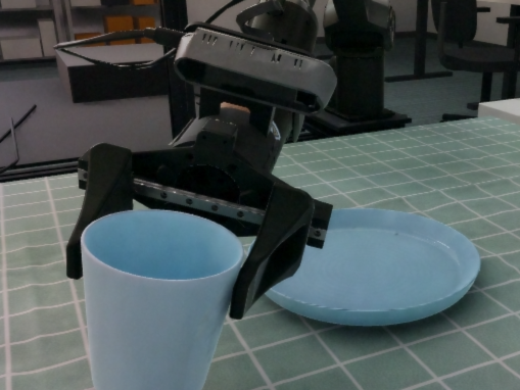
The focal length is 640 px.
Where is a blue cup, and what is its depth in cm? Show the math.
Position in the image: (157, 323)
Edges: (85, 311), (227, 311)
Size in the image = 227 - 85 = 142 px
Actual size ≈ 6.4 cm
Distance from the camera = focal length · actual size / size in the image = 640 · 6.4 / 142 = 28.8 cm
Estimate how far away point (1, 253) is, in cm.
54.7
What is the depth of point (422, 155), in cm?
80.7
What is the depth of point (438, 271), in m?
0.508
